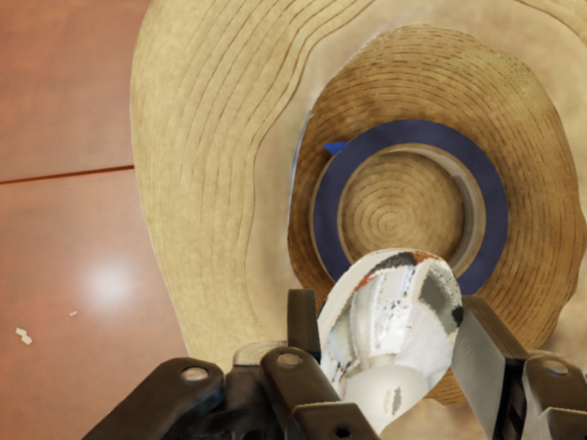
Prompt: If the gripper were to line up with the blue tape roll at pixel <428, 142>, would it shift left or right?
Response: right

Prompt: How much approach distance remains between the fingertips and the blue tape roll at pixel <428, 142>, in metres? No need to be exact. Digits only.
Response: 0.17

